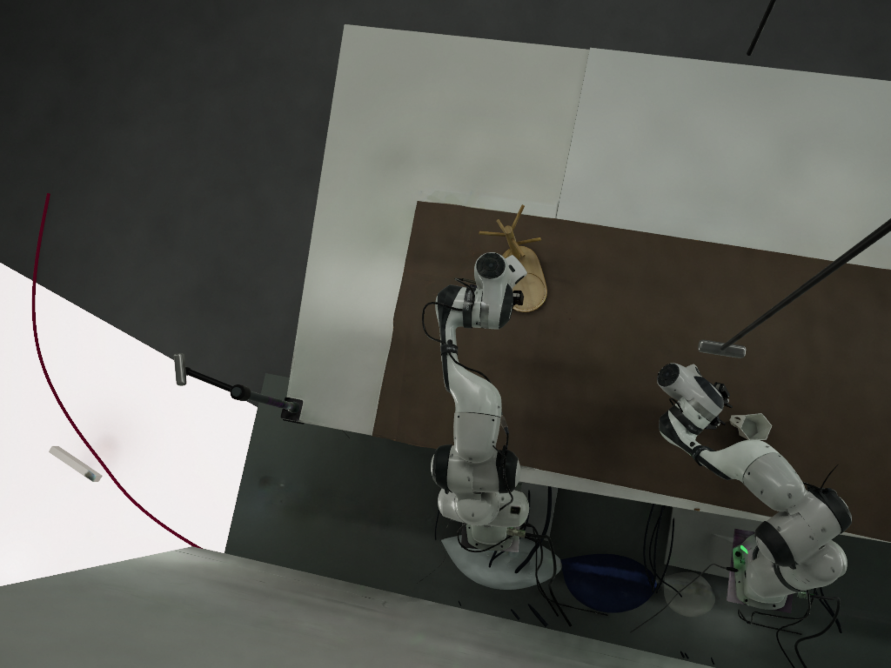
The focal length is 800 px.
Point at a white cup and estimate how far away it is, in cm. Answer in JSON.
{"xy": [749, 424], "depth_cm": 239.3}
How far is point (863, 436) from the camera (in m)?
2.347
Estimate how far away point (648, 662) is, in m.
2.853
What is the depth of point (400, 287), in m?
2.623
